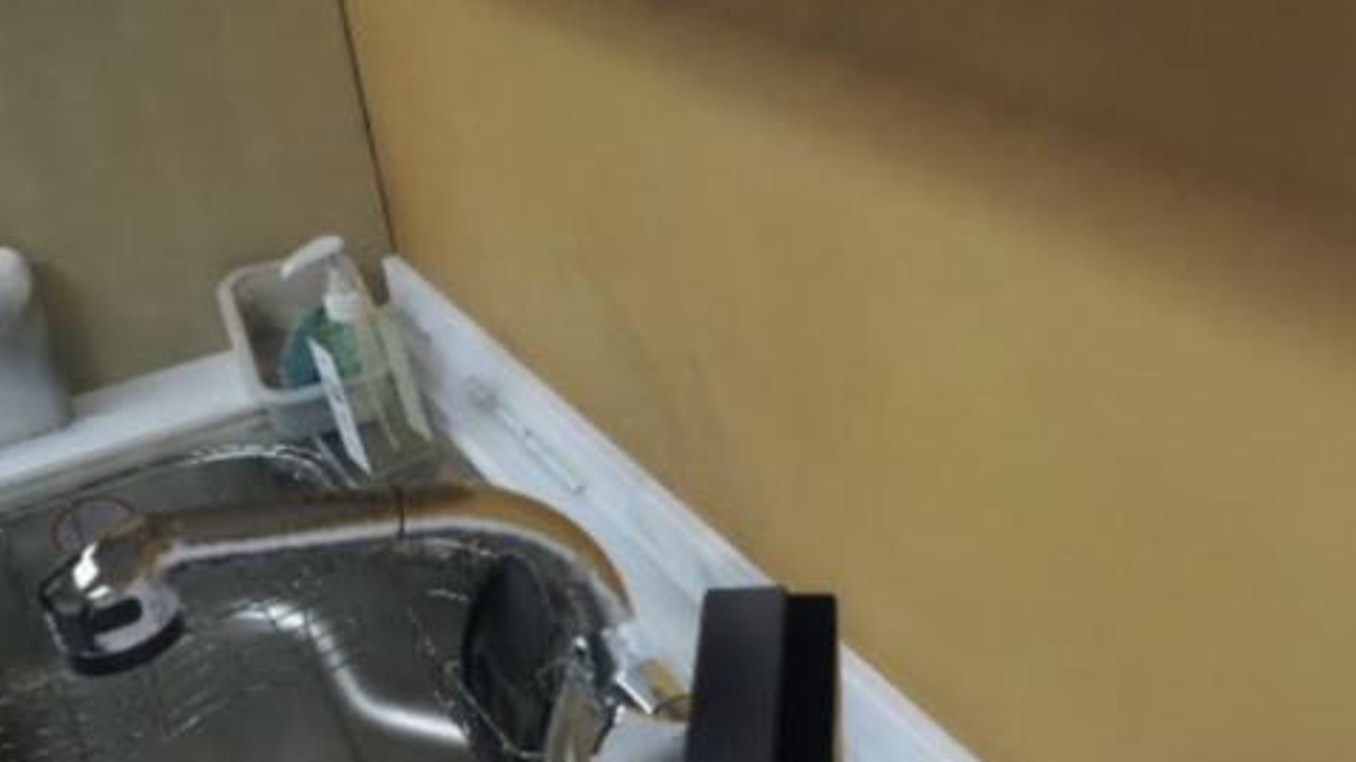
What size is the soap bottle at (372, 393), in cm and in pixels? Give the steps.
Real span ≈ 13.6 cm
Opposite edges: (348, 321), (397, 468)
Apparent span = sqrt((397 - 348)^2 + (468 - 321)^2) = 155 px
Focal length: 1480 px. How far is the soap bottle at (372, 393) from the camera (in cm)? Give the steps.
Distance from the camera = focal length * real span / apparent span = 1480 * 13.6 / 155 = 129.9 cm
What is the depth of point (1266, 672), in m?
0.594
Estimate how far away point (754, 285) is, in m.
0.873
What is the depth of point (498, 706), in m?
1.100
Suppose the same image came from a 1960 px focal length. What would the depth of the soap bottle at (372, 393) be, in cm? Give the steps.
Distance from the camera = focal length * real span / apparent span = 1960 * 13.6 / 155 = 172.0 cm
